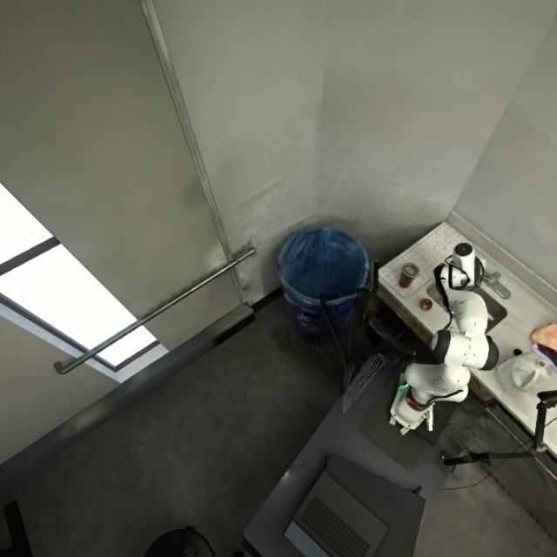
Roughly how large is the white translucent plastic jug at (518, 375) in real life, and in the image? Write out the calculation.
True size ~ 23.2 cm
Opposite edges: (502, 384), (547, 361)
Apparent size = sqrt((547 - 502)**2 + (384 - 361)**2) = 51 px
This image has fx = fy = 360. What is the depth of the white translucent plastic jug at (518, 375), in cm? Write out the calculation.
Distance = focal length * true size / apparent size = 360 * 23.2 / 51 = 163.8 cm
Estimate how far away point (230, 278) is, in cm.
239.9
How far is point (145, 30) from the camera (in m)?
1.101
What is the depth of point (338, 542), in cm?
152.3
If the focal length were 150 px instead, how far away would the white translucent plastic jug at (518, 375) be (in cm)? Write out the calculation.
Distance = focal length * true size / apparent size = 150 * 23.2 / 51 = 68.2 cm
